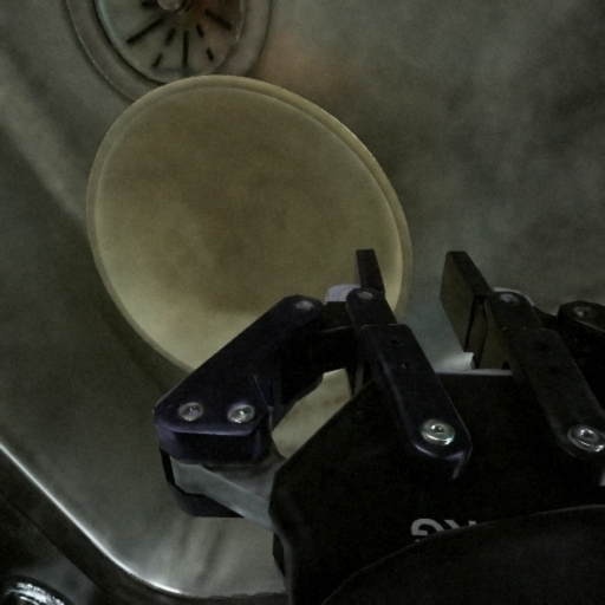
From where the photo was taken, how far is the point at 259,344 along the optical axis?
0.10m

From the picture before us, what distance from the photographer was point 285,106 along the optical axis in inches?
7.21

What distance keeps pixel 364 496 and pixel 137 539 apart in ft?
0.72

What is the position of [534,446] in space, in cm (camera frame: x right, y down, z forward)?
(4.3, 2.7, 8.0)

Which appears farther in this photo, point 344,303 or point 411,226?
point 411,226

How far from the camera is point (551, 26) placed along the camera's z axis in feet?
0.61

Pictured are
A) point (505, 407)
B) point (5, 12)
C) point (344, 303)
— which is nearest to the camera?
point (505, 407)

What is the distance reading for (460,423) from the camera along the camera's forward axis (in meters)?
0.08

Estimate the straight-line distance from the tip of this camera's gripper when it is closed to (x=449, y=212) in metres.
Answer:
0.08

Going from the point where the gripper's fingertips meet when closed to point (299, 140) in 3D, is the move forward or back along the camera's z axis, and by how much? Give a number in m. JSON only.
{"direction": "forward", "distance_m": 0.045}

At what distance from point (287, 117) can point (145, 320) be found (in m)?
0.13

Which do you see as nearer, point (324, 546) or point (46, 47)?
point (324, 546)

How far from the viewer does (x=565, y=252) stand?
8.87 inches

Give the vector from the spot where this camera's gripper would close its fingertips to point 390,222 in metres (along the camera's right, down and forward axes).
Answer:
(-0.003, -0.024, 0.021)

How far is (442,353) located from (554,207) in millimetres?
102

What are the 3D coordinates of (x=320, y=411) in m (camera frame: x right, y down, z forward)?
(0.013, 0.075, 0.295)

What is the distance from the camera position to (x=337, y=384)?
11.66 inches

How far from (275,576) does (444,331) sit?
0.531 ft

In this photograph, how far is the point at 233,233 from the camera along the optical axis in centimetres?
26.1

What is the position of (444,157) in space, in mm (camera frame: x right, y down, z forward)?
(73, -74, 220)

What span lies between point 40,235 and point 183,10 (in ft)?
0.49

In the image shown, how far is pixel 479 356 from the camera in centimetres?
13.1

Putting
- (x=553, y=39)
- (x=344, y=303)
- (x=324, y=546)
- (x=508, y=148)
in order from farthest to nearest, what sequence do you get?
(x=508, y=148) → (x=553, y=39) → (x=344, y=303) → (x=324, y=546)

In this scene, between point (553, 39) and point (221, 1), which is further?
point (221, 1)

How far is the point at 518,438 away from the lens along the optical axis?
0.08 meters

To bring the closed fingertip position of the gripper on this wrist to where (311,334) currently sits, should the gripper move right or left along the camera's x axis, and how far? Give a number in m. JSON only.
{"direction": "left", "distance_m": 0.039}
